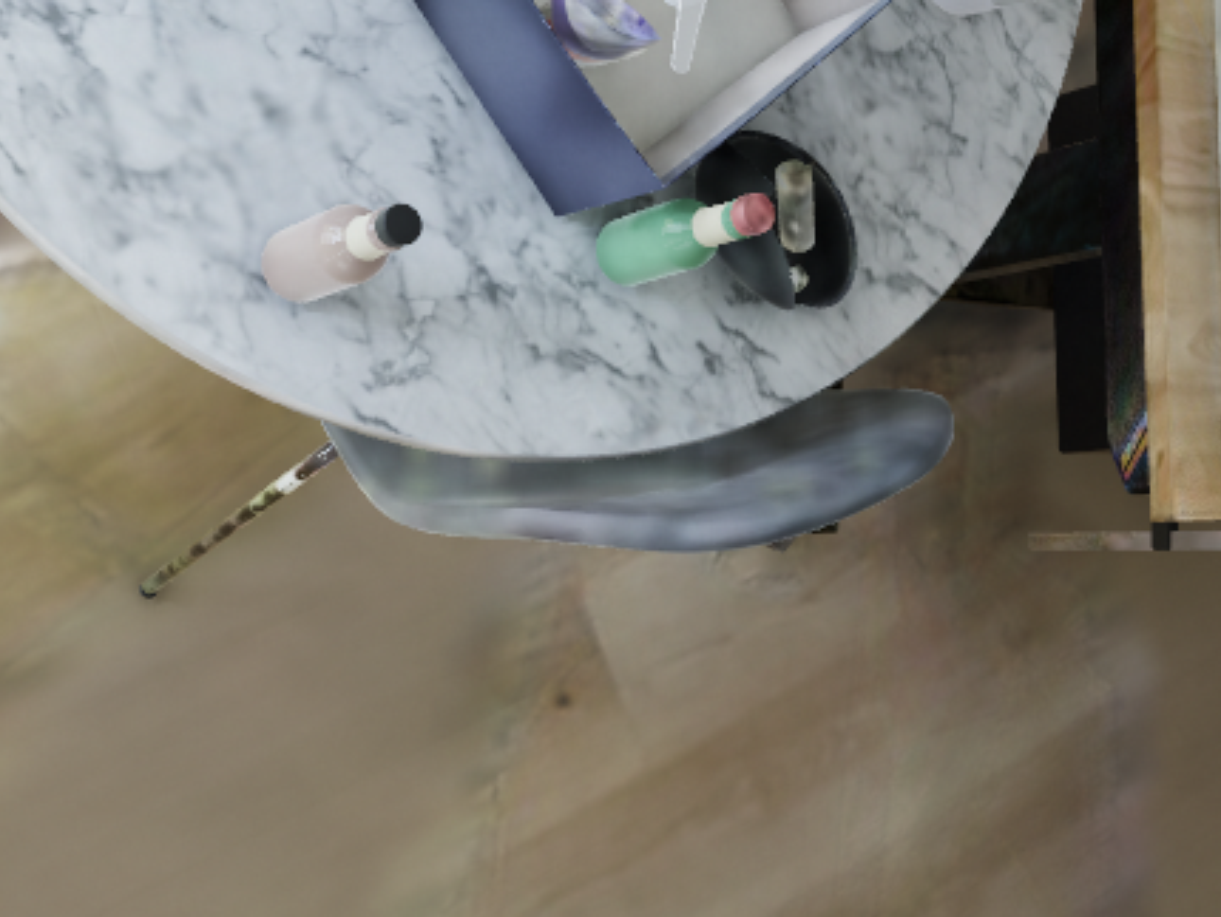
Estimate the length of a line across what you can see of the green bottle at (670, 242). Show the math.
True size ≈ 4.7 cm
Edges: (658, 204), (680, 272)
Size in the image = √((680 - 658)² + (272 - 204)²) = 71 px
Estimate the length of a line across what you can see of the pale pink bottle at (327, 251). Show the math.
True size ≈ 4.7 cm
Edges: (312, 216), (343, 289)
Size in the image = √((343 - 312)² + (289 - 216)²) = 79 px
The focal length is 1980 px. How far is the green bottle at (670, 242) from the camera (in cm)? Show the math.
Distance from the camera = focal length · true size / size in the image = 1980 · 4.7 / 71 = 131.1 cm
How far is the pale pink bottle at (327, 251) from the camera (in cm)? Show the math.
Distance from the camera = focal length · true size / size in the image = 1980 · 4.7 / 79 = 117.8 cm
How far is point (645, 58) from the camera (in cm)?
141.3
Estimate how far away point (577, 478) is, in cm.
157.3
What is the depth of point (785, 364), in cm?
147.1
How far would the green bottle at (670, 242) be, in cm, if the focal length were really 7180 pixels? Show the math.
Distance from the camera = focal length · true size / size in the image = 7180 · 4.7 / 71 = 475.3 cm
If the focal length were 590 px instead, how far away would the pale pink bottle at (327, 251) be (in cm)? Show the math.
Distance from the camera = focal length · true size / size in the image = 590 · 4.7 / 79 = 35.1 cm
